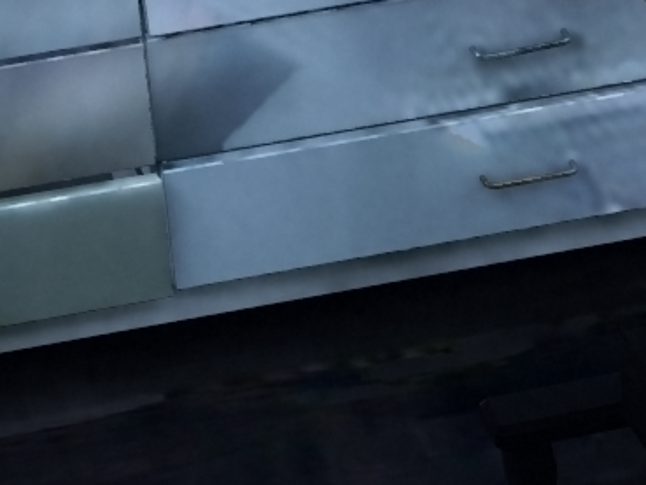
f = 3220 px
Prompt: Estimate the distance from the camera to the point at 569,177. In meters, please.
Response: 3.39 m

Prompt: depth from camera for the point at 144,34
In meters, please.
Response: 3.25 m

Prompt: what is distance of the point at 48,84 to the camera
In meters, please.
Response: 3.23 m

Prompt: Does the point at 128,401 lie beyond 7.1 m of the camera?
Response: no

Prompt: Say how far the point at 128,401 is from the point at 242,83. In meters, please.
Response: 0.36 m

